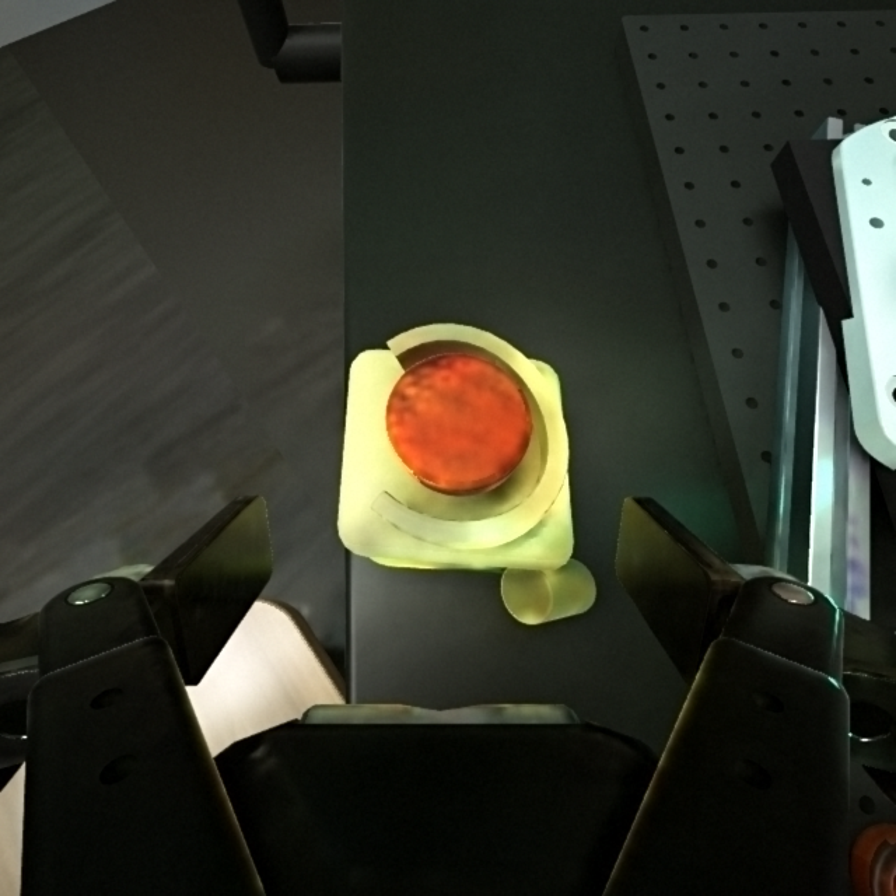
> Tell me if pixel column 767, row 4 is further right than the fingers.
Yes.
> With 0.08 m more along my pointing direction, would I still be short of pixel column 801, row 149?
Yes.
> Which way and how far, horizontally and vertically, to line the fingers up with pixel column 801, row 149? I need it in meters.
Right by 0.161 m, up by 0.123 m.
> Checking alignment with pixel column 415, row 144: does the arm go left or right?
Left.
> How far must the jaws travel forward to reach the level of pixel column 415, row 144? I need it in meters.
Around 0.199 m.
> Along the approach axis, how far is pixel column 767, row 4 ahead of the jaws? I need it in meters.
Around 0.276 m.
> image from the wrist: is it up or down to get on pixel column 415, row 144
Up.
